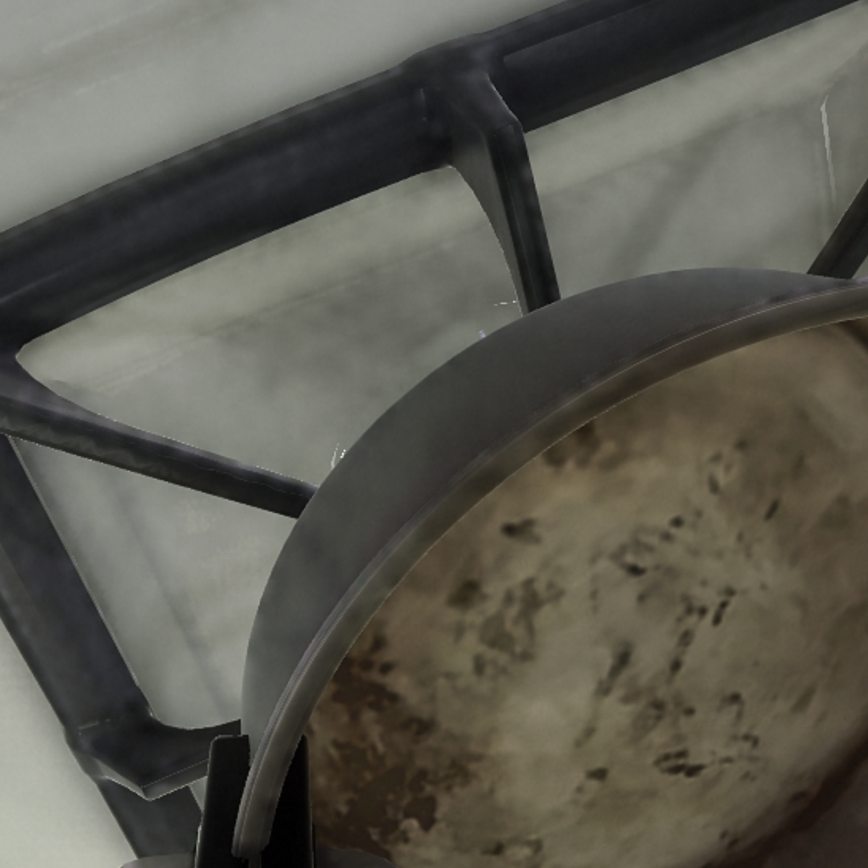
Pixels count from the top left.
Does the direction the gripper faces take it within 4.6 centimeters of the burner grate located at column 246, row 175? (yes/no) no
How far does the TCP still need to travel forward to reach the level of the burner grate located at column 246, row 175 in cm? Answer in a sentence. For the fingertips to be even with the burner grate located at column 246, row 175, the arm must advance 9 centimeters.
